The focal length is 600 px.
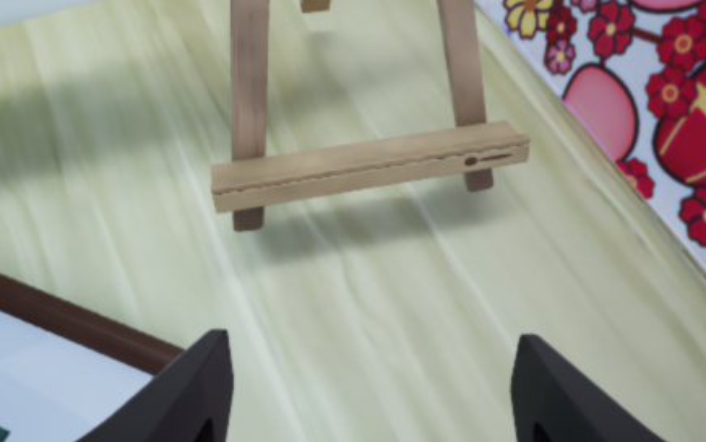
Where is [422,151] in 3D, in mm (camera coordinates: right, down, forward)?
(39, -38, 333)

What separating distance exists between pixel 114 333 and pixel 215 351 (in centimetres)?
28.8

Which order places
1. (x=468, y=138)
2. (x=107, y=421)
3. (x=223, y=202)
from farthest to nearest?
(x=468, y=138), (x=223, y=202), (x=107, y=421)

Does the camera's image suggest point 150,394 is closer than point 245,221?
Yes

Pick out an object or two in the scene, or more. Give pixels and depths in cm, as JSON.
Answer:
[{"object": "light wooden easel stand", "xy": [432, 150], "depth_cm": 33.4}]

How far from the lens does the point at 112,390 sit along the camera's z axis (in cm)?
35.2

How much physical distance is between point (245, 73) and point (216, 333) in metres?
0.238

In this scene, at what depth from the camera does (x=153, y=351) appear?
353 millimetres

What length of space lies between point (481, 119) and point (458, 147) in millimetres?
41

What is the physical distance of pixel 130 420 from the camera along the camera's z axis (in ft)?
0.247

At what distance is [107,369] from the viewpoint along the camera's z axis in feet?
1.173

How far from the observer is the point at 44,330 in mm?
369

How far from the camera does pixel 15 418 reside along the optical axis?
0.344 meters

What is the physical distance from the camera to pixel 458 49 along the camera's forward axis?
0.335 m

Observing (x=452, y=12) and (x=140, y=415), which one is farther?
(x=452, y=12)

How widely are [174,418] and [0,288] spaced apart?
34.7 centimetres

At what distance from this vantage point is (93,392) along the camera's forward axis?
351 mm

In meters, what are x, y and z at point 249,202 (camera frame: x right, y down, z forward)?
(-0.055, -0.010, 0.324)
